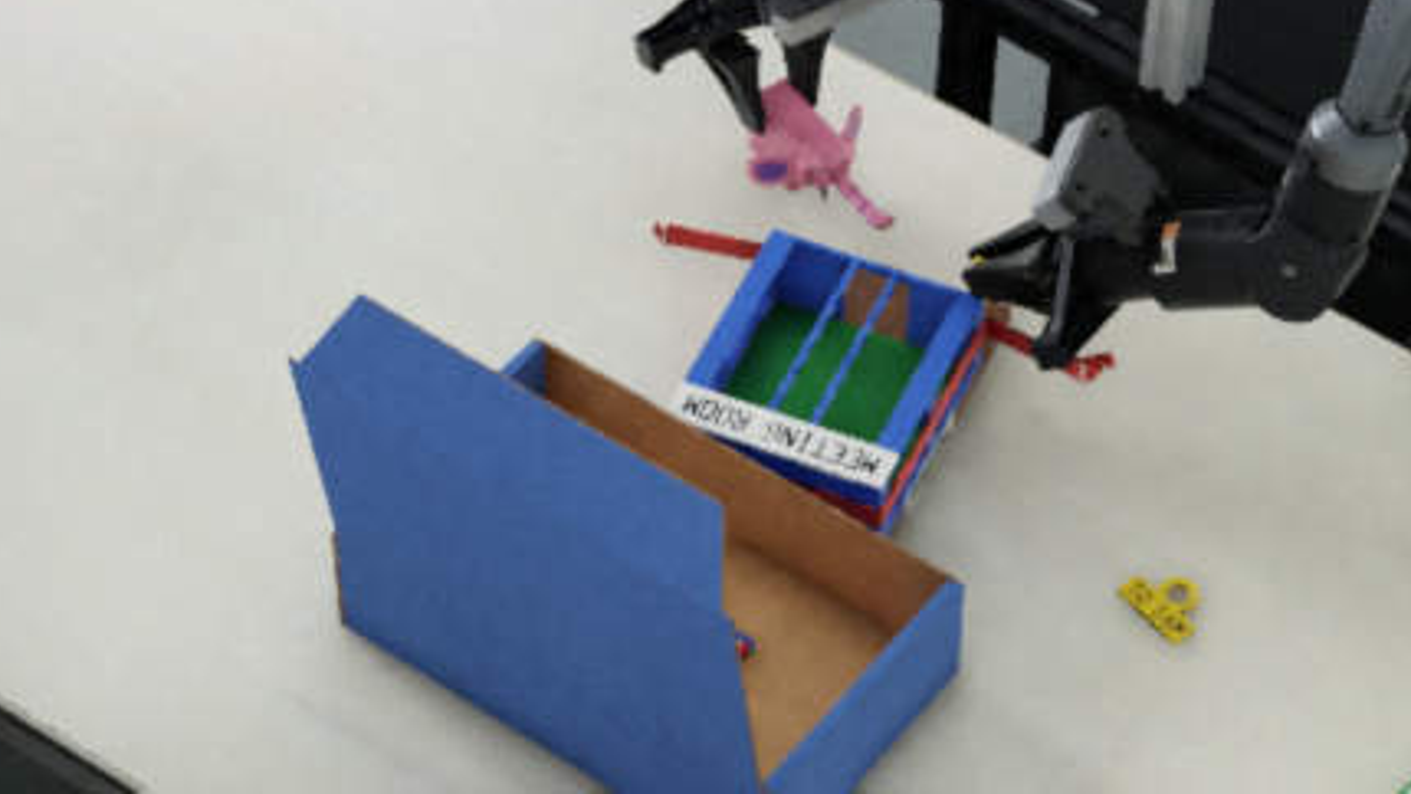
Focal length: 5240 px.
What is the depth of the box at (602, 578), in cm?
295.9
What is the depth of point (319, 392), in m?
2.790
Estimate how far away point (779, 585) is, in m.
3.020
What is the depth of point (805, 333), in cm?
313.7
